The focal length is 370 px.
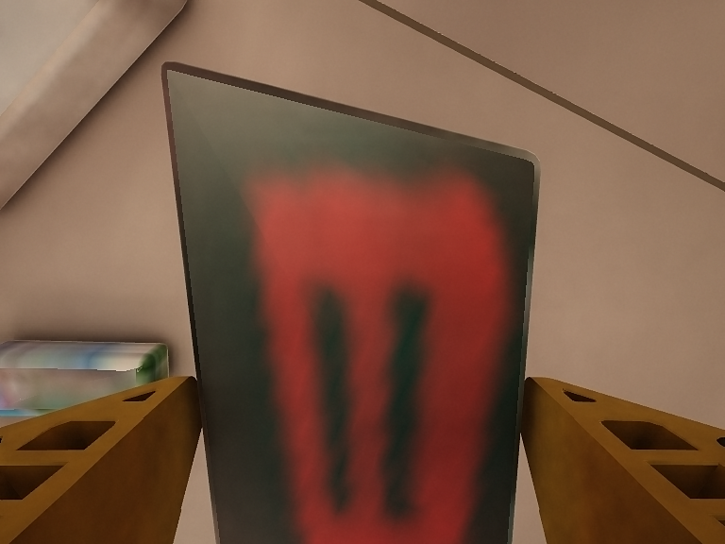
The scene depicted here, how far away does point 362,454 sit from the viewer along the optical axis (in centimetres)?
8.8

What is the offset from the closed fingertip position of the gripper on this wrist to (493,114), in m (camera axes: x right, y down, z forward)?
(0.057, -0.097, 0.070)

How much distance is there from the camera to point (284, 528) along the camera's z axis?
0.095m

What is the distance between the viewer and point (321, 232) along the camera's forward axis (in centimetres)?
7.5

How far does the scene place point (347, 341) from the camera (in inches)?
3.19

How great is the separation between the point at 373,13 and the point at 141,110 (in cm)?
10.7

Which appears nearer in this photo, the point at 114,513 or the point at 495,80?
the point at 114,513

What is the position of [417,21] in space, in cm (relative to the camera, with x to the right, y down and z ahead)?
(2.3, -10.3, 15.4)

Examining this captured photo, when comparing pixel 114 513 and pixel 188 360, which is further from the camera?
pixel 188 360

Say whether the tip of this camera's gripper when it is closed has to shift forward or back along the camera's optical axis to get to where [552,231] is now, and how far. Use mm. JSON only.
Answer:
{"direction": "forward", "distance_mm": 82}

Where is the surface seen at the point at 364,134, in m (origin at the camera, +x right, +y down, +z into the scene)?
(0.000, -0.026, 0.070)

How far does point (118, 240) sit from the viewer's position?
17.6 centimetres

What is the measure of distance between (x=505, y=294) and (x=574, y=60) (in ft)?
0.447

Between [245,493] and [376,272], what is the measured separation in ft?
0.213

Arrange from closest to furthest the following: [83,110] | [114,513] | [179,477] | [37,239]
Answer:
[114,513], [179,477], [83,110], [37,239]

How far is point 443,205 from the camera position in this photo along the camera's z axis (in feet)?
0.240

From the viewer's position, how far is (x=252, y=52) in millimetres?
156

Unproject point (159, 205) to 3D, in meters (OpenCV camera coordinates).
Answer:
(-0.094, -0.031, 0.172)

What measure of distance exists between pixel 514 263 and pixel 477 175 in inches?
0.76

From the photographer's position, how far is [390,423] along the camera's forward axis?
0.086m

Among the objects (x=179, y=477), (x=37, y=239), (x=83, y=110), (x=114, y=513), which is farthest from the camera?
(x=37, y=239)

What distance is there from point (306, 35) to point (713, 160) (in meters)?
0.187

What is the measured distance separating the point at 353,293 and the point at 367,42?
0.414ft

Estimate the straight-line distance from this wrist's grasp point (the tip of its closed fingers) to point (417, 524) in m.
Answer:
0.037

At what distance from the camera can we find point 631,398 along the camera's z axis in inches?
7.75

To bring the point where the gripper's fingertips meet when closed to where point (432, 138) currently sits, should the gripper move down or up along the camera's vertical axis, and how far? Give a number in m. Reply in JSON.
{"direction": "up", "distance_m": 0.054}
